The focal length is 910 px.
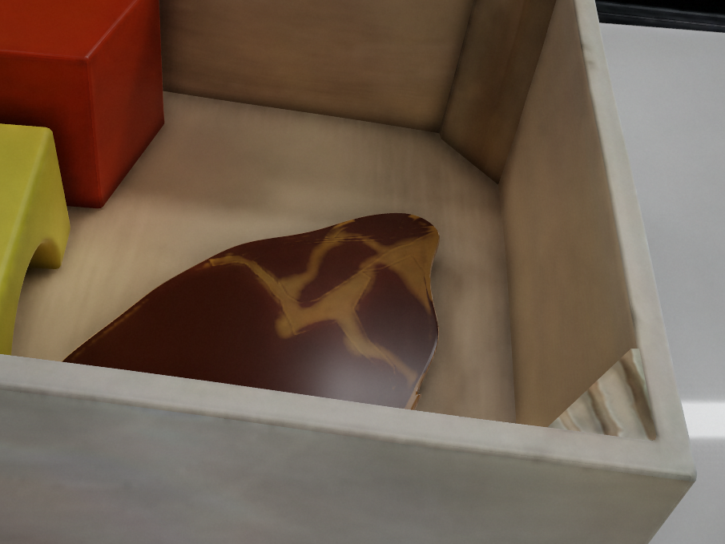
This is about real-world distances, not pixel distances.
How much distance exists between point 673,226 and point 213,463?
15.5 centimetres

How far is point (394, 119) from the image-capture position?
22.5cm

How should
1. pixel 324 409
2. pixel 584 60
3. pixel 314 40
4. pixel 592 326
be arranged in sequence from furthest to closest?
pixel 314 40 → pixel 584 60 → pixel 592 326 → pixel 324 409

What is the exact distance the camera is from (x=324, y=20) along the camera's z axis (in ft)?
0.673

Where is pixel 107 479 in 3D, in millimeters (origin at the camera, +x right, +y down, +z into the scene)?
(-31, 25, 110)

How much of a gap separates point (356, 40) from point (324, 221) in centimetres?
4.3

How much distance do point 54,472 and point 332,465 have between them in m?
0.034

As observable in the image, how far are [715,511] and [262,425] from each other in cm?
11.0

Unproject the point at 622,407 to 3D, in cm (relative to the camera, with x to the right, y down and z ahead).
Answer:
(3.0, 1.6, 10.6)

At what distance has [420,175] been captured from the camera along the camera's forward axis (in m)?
0.216

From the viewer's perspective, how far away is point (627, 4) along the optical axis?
346 mm

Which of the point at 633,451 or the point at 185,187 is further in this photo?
the point at 185,187

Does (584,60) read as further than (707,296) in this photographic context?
No

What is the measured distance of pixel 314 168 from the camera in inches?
8.34

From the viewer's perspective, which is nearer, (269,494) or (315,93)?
(269,494)

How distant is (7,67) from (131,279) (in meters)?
0.046

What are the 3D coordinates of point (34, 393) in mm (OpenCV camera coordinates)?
(-35, 13, 97)

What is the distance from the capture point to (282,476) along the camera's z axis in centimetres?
10.6

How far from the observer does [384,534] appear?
0.374ft

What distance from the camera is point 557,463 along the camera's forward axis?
3.94 inches

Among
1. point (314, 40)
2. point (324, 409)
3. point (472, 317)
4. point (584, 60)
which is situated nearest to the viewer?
point (324, 409)

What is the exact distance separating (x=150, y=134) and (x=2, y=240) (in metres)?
0.066

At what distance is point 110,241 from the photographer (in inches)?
7.40
